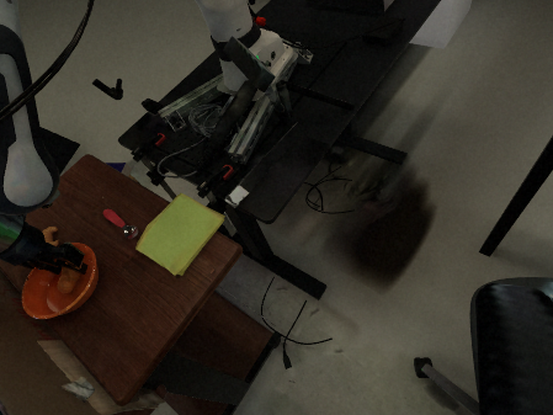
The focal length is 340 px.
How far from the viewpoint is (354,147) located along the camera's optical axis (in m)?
1.752

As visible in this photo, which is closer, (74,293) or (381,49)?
(74,293)

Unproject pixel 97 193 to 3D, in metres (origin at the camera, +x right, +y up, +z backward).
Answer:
(-0.458, 0.037, -0.881)

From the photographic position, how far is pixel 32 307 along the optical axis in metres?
0.702

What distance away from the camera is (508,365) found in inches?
18.03

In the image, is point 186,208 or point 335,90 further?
point 335,90

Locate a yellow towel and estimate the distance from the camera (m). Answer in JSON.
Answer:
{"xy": [175, 243], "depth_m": 0.738}

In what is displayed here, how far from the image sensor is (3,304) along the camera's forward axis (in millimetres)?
713

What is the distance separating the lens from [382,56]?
3.253 ft

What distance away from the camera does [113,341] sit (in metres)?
0.659

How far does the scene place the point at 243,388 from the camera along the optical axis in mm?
1184

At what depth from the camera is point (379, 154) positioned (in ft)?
5.515

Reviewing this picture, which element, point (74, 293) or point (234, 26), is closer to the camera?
point (74, 293)

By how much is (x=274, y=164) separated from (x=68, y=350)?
58.7 centimetres

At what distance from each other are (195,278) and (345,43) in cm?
83.9

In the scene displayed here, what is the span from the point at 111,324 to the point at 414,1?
127.5 cm

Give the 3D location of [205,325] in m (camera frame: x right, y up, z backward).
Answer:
(-0.278, -0.461, -1.367)

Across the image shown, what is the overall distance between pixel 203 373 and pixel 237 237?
0.763 metres
